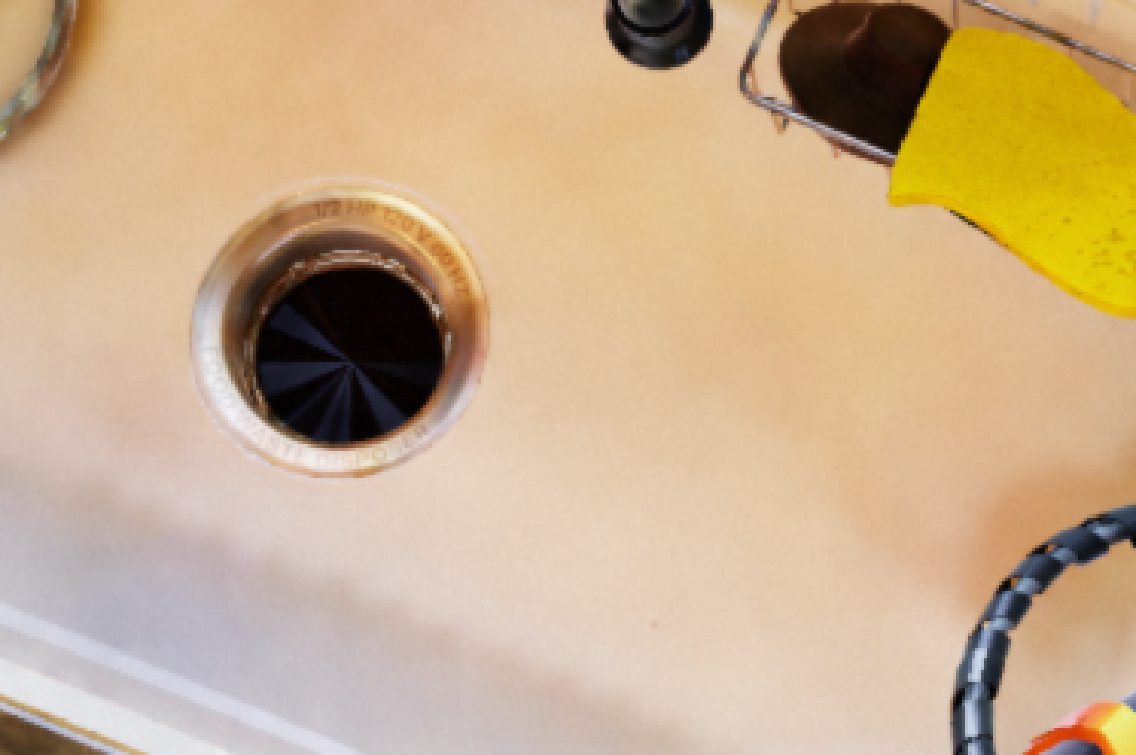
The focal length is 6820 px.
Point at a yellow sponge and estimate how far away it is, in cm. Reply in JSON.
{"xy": [1027, 105], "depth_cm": 248.9}
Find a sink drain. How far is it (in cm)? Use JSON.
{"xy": [379, 379], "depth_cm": 268.9}
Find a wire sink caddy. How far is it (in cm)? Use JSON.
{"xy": [851, 141], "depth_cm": 250.6}
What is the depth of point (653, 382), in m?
2.632
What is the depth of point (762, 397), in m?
2.627
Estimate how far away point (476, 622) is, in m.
2.607
